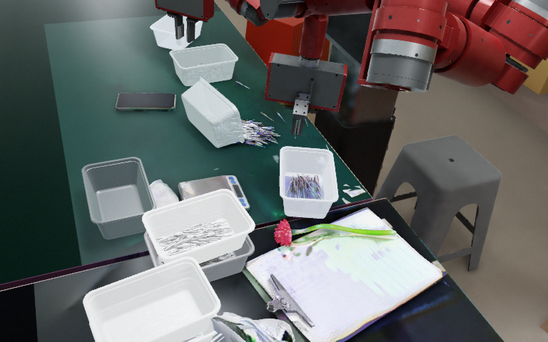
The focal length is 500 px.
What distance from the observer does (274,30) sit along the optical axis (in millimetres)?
2617

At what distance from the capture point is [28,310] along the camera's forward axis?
80.9 centimetres

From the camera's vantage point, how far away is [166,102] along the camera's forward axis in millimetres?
1287

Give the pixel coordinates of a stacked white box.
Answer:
(188, 211)

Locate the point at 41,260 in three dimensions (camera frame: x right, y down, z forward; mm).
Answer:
(-412, 158, 878)

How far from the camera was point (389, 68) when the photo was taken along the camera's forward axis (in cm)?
61.4

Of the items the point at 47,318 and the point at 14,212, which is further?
the point at 14,212

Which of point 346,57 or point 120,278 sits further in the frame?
point 346,57

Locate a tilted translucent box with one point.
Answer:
(200, 110)

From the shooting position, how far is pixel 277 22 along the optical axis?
8.474 ft

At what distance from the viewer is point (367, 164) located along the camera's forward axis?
1391 millimetres

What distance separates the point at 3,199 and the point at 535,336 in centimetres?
173.5

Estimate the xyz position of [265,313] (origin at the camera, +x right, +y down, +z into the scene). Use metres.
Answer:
(-0.015, 0.243, 0.844)

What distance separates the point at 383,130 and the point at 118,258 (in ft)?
2.514

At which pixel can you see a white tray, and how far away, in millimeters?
(308,207), 990 millimeters

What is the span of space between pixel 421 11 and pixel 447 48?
0.315 feet

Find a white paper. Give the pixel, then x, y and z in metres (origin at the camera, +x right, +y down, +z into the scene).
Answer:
[347, 270], at (0.138, 0.185, 0.924)

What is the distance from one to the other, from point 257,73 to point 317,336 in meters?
0.879

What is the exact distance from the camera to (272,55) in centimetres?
95.6

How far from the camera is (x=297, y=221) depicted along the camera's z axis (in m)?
1.019
